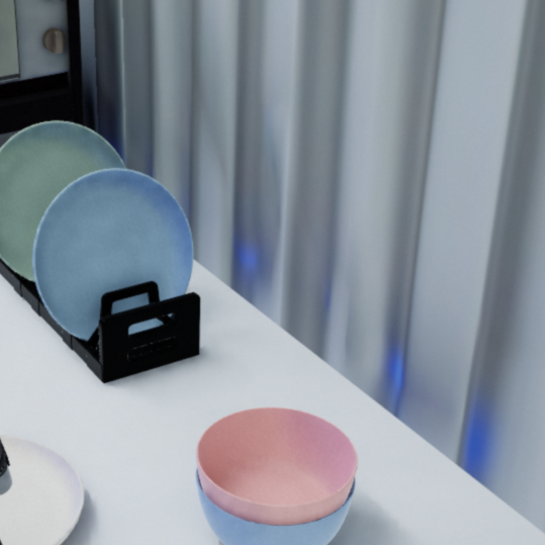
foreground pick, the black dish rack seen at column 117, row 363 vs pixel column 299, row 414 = Pixel column 299, row 414.
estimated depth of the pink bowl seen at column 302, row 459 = 1083 mm.
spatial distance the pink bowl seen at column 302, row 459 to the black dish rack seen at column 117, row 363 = 271 mm.
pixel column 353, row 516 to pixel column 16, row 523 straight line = 311 mm.
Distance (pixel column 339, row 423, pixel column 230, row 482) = 188 mm.
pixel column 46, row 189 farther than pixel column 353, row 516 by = 335 mm.
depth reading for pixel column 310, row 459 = 1079 mm.
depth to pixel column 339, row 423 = 1213 mm.
